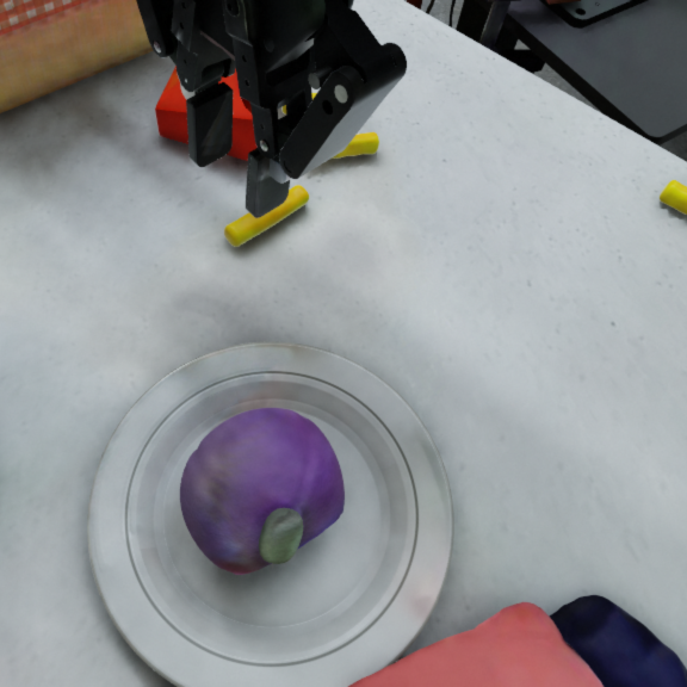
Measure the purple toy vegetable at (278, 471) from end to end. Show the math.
Real size ≈ 6.5 cm
Endpoints: (194, 541), (324, 434)
Size in the image = √((324 − 194)² + (541 − 434)²) = 168 px
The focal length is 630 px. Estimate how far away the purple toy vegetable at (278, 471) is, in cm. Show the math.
Distance = focal length × real size ÷ size in the image = 630 × 6.5 ÷ 168 = 24.4 cm
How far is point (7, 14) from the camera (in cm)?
34.1
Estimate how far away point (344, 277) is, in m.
0.358
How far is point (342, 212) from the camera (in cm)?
37.9
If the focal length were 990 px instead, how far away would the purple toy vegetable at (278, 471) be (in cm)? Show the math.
Distance = focal length × real size ÷ size in the image = 990 × 6.5 ÷ 168 = 38.3 cm
